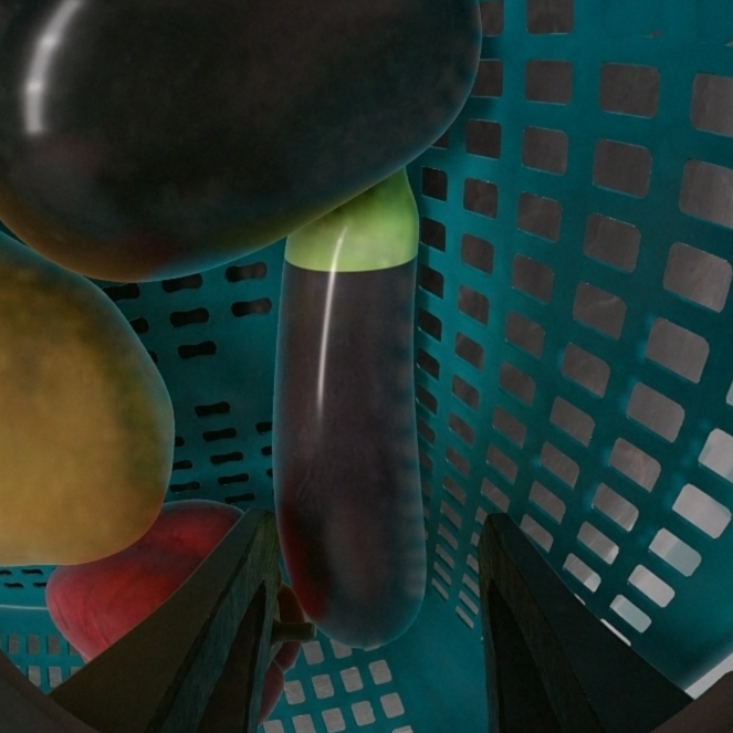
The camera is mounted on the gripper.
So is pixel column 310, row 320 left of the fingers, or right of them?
left

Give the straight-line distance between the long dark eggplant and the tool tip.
about 3.4 centimetres

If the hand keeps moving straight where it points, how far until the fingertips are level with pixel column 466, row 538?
about 1.0 centimetres

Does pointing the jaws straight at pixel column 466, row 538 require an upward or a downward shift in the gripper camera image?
down

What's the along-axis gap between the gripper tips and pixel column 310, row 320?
about 1.0 centimetres

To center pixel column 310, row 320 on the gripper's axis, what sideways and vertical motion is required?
1.2 centimetres left and 4.9 centimetres up

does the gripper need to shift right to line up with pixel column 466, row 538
yes

